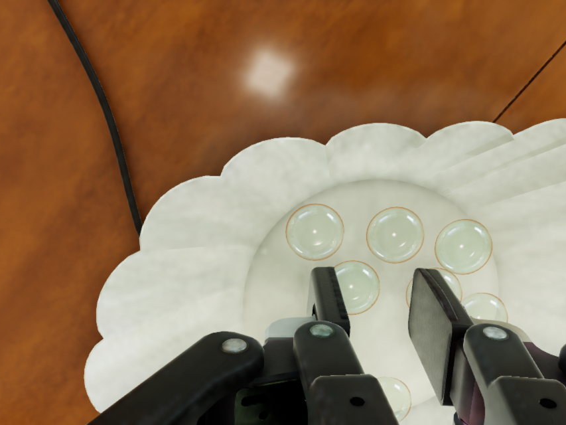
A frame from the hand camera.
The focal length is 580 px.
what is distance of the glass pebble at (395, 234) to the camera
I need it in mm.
Close to 171 mm.
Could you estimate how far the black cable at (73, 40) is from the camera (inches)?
It's 6.4 in away.
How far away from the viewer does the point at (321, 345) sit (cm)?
Close to 11.5 cm.
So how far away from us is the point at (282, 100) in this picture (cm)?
17.1 cm.
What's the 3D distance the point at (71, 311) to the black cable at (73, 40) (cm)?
Around 8.4 cm, point to point.
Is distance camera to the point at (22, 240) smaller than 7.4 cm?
no
